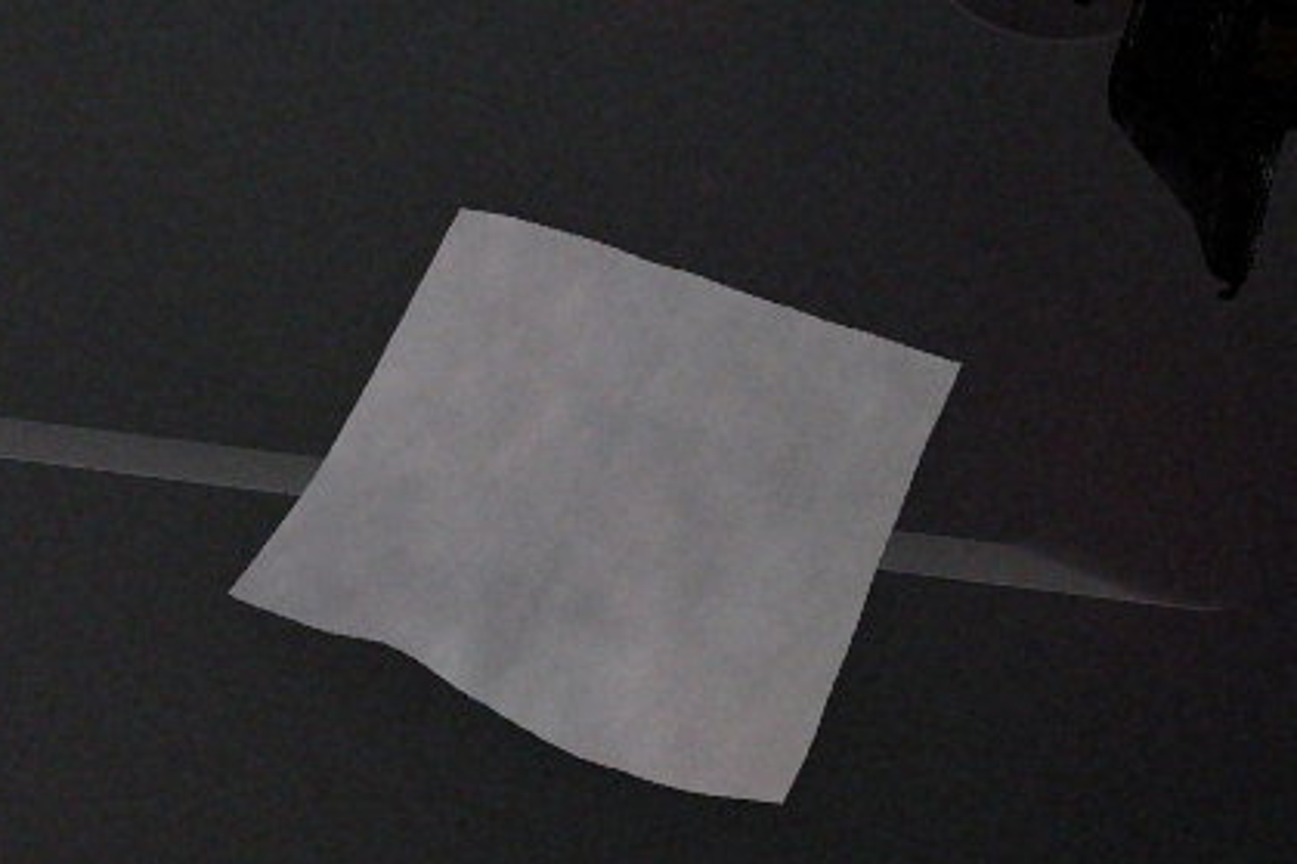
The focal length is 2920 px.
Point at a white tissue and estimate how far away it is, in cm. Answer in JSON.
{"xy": [558, 528], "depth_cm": 53.9}
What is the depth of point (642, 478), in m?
0.547
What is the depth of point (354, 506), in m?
0.540
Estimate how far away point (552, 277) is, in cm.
57.8
